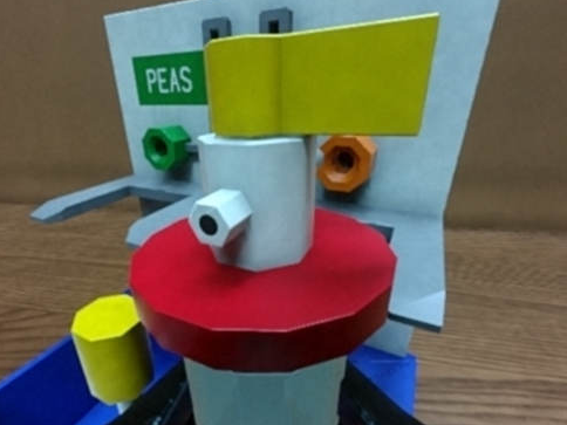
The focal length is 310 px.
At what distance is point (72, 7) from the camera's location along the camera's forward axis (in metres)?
0.40

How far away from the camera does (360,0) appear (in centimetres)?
11.2

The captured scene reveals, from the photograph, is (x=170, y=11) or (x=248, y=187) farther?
(x=170, y=11)

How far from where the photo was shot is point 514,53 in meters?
0.38

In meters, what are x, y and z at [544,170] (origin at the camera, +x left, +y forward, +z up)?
(-0.305, 0.416, 0.046)

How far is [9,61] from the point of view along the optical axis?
1.417 ft

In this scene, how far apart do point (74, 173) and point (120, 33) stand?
42.9 centimetres

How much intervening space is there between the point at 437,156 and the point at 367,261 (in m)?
0.08

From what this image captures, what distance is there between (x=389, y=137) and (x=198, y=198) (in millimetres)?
82

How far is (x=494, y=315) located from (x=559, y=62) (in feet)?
0.93

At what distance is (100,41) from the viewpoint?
413mm

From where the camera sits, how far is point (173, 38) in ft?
0.46

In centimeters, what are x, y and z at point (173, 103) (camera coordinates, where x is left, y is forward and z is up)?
(5.5, 15.2, 5.2)

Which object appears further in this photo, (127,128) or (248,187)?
(127,128)

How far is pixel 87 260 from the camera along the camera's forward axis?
1.127ft

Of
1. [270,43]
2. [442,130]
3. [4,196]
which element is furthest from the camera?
[4,196]

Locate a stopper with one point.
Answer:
[214,286]

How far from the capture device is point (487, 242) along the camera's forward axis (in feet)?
1.36
